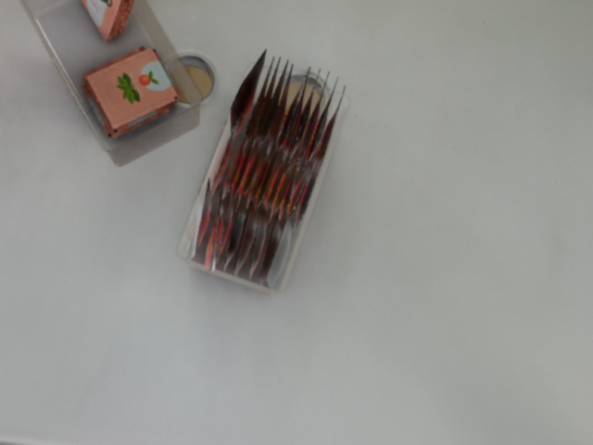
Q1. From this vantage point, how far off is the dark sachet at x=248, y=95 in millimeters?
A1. 720

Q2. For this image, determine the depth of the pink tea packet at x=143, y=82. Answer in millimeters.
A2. 743

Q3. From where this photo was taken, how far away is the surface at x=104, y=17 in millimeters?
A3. 762

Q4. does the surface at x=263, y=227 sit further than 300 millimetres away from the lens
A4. yes

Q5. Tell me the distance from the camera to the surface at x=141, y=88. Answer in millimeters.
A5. 741

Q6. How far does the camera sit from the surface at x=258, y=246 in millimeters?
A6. 680

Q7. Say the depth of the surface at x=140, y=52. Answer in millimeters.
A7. 752

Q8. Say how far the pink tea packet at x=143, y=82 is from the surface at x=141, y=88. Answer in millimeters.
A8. 8

